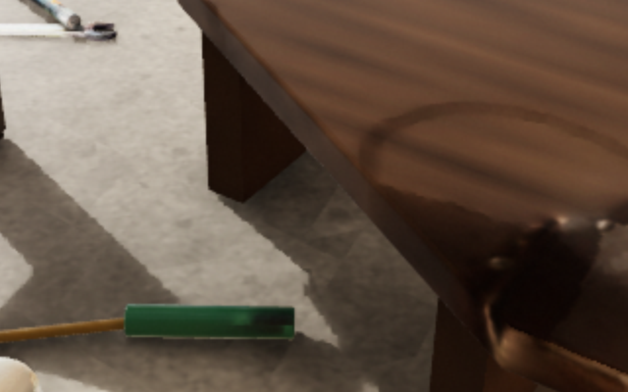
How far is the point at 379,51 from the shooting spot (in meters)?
0.689

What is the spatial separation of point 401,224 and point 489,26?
7.77 inches

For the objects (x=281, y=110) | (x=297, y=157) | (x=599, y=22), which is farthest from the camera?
(x=297, y=157)

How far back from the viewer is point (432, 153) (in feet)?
1.985

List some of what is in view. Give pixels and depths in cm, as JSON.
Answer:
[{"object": "screwdriver", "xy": [156, 314], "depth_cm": 73.1}, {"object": "spanner", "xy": [24, 28], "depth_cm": 105.0}]

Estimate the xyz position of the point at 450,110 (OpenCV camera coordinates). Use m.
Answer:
(0.071, -0.045, 0.639)

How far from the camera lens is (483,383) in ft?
2.003

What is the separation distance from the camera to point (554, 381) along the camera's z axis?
0.500 metres

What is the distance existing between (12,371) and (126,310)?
19.9cm

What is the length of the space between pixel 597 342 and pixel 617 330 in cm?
1.2

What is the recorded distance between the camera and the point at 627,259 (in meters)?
0.538

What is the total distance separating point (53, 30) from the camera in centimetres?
104.9

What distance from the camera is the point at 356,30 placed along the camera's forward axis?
2.327 feet

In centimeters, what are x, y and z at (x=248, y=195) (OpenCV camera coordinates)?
(-4.6, -0.1, 86.0)

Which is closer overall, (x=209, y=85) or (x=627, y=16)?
(x=627, y=16)

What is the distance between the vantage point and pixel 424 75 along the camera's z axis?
668mm

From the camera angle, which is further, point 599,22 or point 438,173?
point 599,22

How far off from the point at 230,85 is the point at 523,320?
0.357 metres
